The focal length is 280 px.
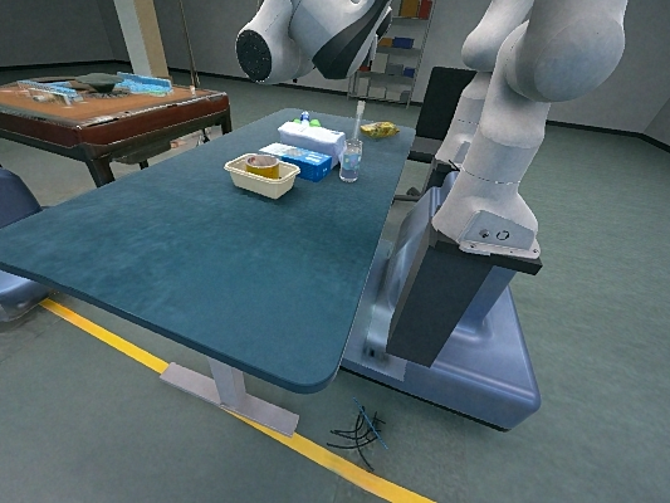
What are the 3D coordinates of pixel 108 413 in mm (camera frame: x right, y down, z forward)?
(-803, 570, 924)

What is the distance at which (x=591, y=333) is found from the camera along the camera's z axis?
60.23 inches

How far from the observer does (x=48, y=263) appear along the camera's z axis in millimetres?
462

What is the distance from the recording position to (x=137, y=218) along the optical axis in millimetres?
599

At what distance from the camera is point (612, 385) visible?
51.47 inches

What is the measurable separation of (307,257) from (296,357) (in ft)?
0.730

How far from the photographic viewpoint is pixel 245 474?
2.817 feet

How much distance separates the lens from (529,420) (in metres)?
1.132

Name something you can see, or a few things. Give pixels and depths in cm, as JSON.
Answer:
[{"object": "clear jar", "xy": [355, 151], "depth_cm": 81.0}, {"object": "beige plastic box", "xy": [265, 186], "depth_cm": 71.5}, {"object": "white package", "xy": [303, 140], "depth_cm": 89.6}, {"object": "golden snack packet", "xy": [380, 132], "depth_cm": 125.1}]

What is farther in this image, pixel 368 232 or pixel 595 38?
pixel 368 232

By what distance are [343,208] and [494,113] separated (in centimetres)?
36.4

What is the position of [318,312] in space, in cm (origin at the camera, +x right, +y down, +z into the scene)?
(-3.1, 10.0, 45.8)

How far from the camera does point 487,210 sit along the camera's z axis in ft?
1.902

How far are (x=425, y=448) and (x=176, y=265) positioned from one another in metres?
1.020

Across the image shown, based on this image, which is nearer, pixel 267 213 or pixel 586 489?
pixel 267 213

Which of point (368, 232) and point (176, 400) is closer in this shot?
point (368, 232)

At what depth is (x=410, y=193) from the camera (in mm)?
2488

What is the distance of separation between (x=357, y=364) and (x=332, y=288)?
0.614 metres
